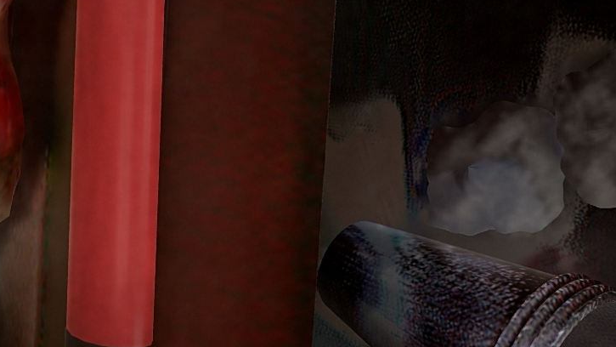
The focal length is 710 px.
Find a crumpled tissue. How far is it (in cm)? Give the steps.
Position in the image: (468, 174)
Edges: (492, 103), (497, 231)
Size in the image = √((497 − 492)² + (231 − 103)²) = 128 px
Physical size ≈ 6.3 cm
Depth = focal length × physical size / size in the image = 710 × 6.3 / 128 = 34.9 cm
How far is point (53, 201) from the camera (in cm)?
10.1
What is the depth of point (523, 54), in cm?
37.3
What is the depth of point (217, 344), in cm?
8.6
